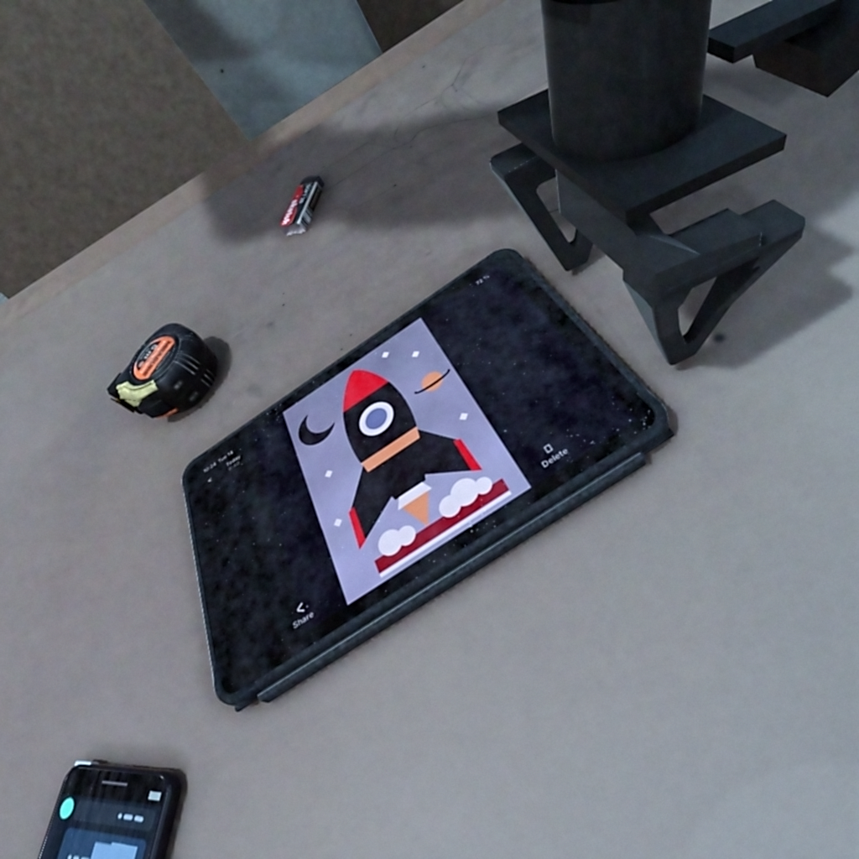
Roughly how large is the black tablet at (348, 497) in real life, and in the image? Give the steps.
Actual span ≈ 25.7 cm
Endpoints: (199, 592), (599, 339)
Span in the image = √((599 − 199)² + (592 − 339)²) = 473 px
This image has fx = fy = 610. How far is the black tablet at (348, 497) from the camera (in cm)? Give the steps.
Distance = focal length × actual span / span in the image = 610 × 25.7 / 473 = 33.1 cm
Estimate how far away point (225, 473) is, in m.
0.383
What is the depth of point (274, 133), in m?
0.647
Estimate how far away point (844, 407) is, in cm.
25.8
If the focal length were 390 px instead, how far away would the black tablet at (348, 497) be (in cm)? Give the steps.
Distance = focal length × actual span / span in the image = 390 × 25.7 / 473 = 21.2 cm
